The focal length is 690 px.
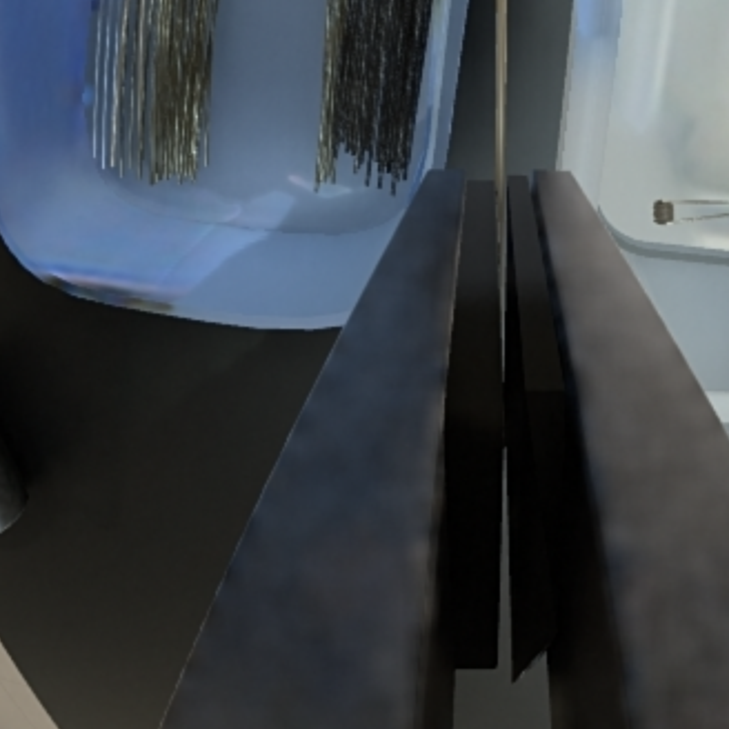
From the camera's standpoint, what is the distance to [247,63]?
0.12 meters

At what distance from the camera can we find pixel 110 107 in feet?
0.42

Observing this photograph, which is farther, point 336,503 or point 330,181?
point 330,181

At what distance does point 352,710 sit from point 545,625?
0.78 inches

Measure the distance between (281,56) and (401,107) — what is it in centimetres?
2.5

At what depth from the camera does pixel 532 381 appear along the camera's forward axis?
0.111 ft

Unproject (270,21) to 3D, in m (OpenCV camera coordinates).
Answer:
(-0.019, -0.062, 0.115)

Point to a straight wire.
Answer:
(501, 158)

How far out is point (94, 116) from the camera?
0.13 meters

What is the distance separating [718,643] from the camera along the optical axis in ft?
0.06

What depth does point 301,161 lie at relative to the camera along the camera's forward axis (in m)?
0.13

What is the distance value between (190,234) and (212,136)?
0.02m

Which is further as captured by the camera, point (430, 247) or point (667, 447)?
point (430, 247)

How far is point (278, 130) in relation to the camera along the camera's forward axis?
4.91 inches

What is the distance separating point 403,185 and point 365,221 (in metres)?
0.01

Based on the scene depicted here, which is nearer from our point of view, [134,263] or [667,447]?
[667,447]

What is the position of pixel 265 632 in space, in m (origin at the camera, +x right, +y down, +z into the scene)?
(-0.004, 0.009, 0.022)

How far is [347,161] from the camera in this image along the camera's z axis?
0.13 metres
